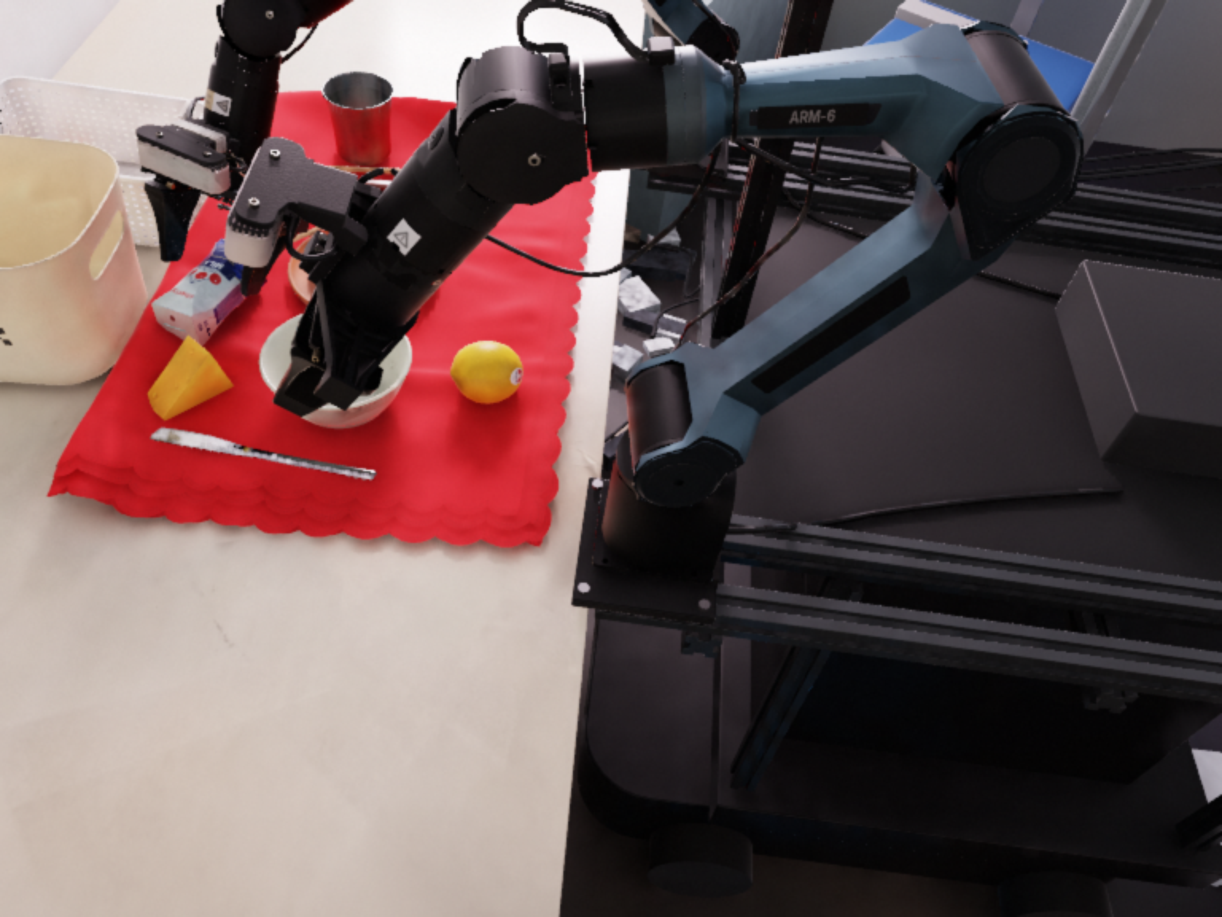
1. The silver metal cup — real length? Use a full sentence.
Lengthwise, the silver metal cup comes in at around 4.0 in.
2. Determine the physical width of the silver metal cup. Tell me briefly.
Measured across, the silver metal cup comes to 2.5 in.
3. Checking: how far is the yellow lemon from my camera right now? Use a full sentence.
The yellow lemon has a depth from the camera of 34.0 in.
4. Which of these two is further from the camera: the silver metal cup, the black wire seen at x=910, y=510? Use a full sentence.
Of the silver metal cup and the black wire seen at x=910, y=510, the one sitting further away is the silver metal cup.
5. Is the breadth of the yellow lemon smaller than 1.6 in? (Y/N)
N
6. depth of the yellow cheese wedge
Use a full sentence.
The yellow cheese wedge appears at a camera distance of 33.5 in.
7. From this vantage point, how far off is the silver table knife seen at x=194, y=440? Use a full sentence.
The z-distance from the camera to the silver table knife seen at x=194, y=440 is 32.8 in.
